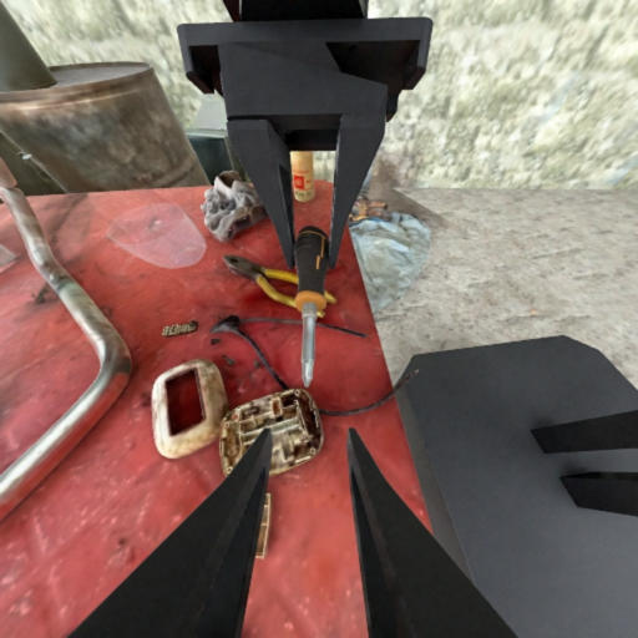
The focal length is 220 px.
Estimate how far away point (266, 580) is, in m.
0.144
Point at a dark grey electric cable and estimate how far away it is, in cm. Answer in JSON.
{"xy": [227, 325], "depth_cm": 25.2}
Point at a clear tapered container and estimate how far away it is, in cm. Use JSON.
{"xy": [151, 242], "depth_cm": 25.4}
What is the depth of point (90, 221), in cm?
40.1
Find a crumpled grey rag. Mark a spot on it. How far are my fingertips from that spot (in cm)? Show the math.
Where the fingertips would meet: pixel (309, 436), depth ≈ 10.7 cm
Crumpled grey rag: pixel (233, 216), depth ≈ 33.7 cm
Forward = object depth - fingertip depth = 33.7 - 10.7 = 23.0 cm
Right of the fingertips ≈ -12.9 cm
Down from the fingertips ≈ -21.9 cm
Straight-line distance = √(forward² + right² + down²) = √(23.0² + (-12.9)² + (-21.9)²) = 34.3 cm
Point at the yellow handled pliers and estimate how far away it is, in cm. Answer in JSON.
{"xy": [259, 272], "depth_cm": 29.6}
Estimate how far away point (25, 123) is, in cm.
61.1
